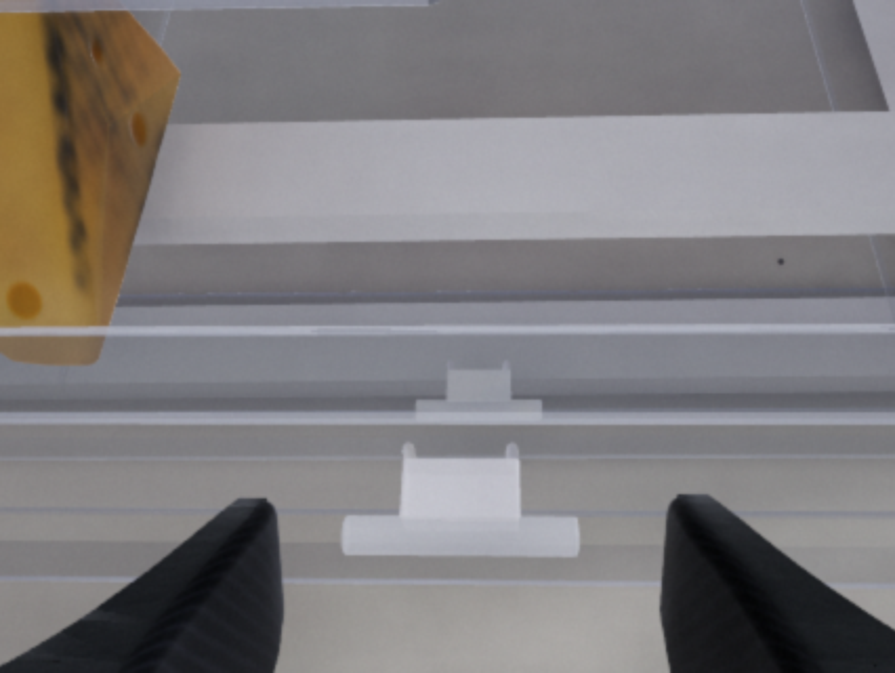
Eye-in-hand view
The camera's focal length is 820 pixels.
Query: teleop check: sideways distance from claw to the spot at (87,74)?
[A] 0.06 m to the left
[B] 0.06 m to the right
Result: A
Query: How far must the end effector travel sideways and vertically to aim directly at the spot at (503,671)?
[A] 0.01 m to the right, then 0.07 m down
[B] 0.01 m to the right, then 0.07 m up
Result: A
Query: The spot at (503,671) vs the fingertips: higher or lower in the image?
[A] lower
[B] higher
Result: A
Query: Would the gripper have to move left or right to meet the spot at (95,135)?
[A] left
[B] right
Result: A
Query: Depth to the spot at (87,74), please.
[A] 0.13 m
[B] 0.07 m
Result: A
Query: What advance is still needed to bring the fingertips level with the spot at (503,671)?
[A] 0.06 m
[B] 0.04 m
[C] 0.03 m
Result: A
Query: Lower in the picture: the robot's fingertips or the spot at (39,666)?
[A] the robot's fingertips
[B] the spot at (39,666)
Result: B
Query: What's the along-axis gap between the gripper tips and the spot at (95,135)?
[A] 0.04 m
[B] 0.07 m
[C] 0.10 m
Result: A
